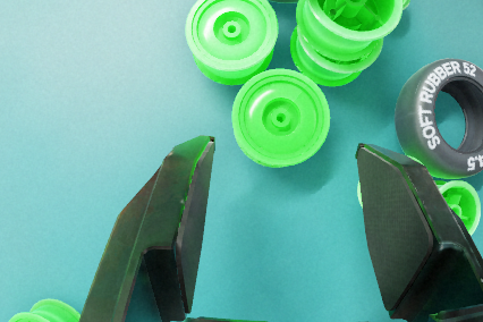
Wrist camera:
Query: How far to the side of the end effector does the green hub seen at (272,101) lie (cm)? Just the number. Positive means right.
Result: -0.6
Query: Operator question: how far should I jog the arm left/right and up/down to center on point (429,109) (cm)? Just the number. Positive means right and up.
Result: +5.3, +0.4
Query: Question for the scene: gripper goes 4 cm ahead in its facing direction — is the green hub seen at (272,101) still beyond it? Answer yes or no.
Result: no
Query: I need to line up with the lettered tire seen at (473,103). How far sideways (cm)? Just the number. Positive means right.
Result: +8.8
Query: How far must I push the gripper forward so the fingertips line up with the lettered tire seen at (473,103) (cm)? Just the number.
Result: 3.8
Query: What's the approach-axis offset to point (429,109) from the fingertips (cm)? Just the number.
Result: 1.7
